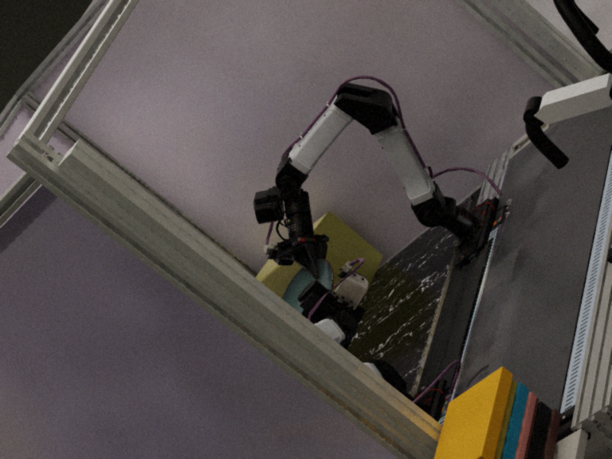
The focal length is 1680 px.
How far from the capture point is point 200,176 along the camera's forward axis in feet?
14.147

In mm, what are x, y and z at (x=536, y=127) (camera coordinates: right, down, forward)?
(411, -181, 2995)

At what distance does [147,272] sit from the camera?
9.187ft

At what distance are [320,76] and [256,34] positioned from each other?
0.600ft

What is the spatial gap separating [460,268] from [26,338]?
1137 millimetres

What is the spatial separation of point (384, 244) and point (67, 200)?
1714 mm

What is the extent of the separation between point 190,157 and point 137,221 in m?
1.601

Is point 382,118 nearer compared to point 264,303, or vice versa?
point 264,303

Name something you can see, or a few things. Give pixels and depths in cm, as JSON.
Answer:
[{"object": "book", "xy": [464, 435], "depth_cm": 275.1}]

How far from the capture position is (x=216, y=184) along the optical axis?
431.5 centimetres

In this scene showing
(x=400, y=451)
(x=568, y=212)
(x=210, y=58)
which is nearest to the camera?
(x=400, y=451)

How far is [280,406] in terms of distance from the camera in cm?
291.3

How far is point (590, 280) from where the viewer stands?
3112mm

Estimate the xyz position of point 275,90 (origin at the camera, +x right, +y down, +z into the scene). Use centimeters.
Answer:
(-7.5, -33.8, 408.5)

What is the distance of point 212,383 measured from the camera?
115.09 inches

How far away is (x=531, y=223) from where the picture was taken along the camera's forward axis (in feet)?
11.617

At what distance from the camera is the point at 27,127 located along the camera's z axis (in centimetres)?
269.1

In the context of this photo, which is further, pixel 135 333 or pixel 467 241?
pixel 467 241
